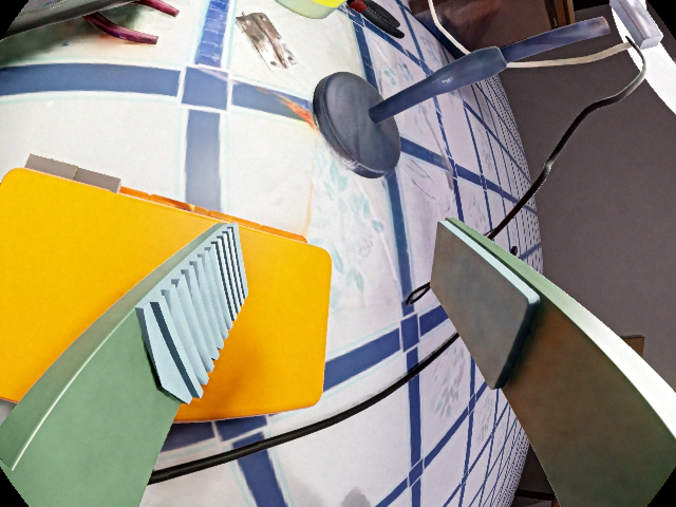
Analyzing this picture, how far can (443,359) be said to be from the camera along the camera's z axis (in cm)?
35.5

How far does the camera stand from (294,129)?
0.703ft

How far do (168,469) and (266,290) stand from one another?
0.418 ft

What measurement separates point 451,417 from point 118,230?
0.489 metres

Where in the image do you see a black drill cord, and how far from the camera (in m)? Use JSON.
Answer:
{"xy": [171, 473], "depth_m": 0.102}

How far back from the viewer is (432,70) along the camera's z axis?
48.3 centimetres

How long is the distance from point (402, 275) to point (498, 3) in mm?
758

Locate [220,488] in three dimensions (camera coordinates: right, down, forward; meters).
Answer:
(-0.084, 0.167, 0.133)

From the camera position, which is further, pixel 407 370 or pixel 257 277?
pixel 407 370

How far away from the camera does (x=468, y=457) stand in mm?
443

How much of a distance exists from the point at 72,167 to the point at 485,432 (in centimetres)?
82.1

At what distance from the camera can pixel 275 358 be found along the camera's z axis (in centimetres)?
13.5

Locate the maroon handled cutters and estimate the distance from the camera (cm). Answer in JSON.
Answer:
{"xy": [151, 40], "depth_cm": 12.2}

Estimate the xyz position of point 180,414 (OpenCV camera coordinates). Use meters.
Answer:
(-0.072, 0.073, 0.096)

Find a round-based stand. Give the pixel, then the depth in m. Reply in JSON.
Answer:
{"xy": [373, 146], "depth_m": 0.255}

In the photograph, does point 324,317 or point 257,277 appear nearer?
point 257,277

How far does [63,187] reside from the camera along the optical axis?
0.233ft

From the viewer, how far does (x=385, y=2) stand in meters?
0.399

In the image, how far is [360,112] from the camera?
24.5 centimetres

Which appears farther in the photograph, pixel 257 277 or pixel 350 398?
pixel 350 398
